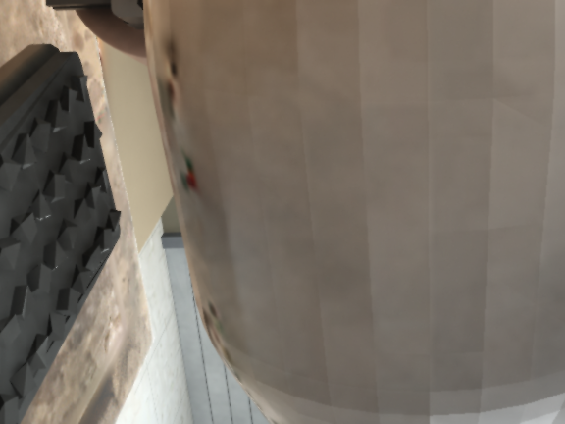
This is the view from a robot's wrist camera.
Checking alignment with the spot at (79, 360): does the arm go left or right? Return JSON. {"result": "left"}
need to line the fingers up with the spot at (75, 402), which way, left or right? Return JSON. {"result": "left"}
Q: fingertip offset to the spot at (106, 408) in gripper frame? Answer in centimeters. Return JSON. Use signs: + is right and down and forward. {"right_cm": -16.7, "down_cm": 30.2, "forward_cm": 25.0}
